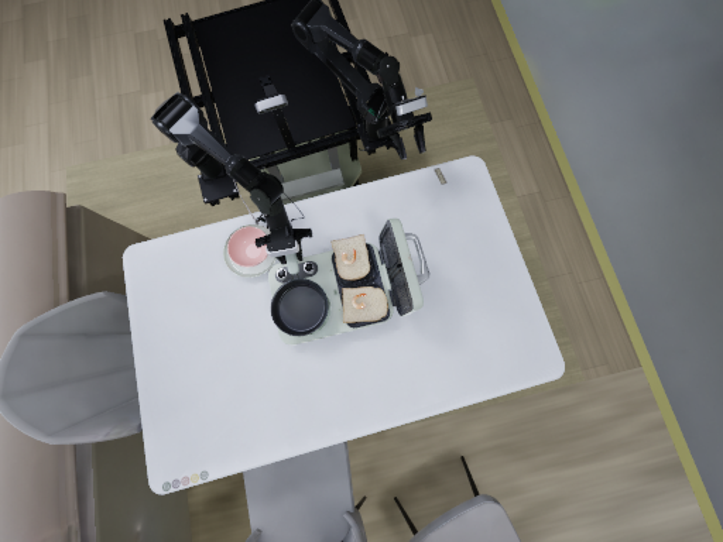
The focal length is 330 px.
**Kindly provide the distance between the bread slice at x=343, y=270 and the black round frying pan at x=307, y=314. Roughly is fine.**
Approx. 17 cm

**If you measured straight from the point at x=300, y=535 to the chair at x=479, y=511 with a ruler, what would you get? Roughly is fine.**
Approx. 63 cm

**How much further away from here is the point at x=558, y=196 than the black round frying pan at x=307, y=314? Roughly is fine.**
Approx. 95 cm

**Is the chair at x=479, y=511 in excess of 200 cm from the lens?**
Nope

